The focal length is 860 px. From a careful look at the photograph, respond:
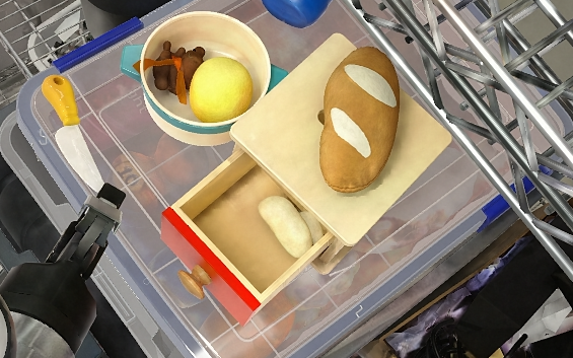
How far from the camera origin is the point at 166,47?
0.850 meters

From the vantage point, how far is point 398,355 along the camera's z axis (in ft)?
3.196

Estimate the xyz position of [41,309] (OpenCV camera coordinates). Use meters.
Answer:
(-0.176, 0.094, 0.619)

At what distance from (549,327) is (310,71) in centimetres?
47.4

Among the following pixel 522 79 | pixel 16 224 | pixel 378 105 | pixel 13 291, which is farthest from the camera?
pixel 16 224

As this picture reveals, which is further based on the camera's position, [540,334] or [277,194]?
[540,334]

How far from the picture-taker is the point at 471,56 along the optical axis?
365 millimetres

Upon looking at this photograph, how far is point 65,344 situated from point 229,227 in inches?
9.54

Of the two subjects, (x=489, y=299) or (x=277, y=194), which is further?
(x=489, y=299)

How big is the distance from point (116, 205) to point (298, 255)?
0.173m

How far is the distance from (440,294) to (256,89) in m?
0.327

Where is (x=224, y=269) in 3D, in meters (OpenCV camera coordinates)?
(-0.052, 0.076, 0.720)

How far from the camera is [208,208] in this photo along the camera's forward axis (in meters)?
0.823

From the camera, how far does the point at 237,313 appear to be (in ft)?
2.529

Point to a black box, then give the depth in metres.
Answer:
[520,286], 0.927 metres

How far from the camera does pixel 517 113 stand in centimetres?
34.7

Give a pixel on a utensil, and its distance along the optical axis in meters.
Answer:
[66, 143], 0.772 meters

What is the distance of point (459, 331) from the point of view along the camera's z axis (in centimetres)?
95.9

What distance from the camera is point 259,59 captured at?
0.857m
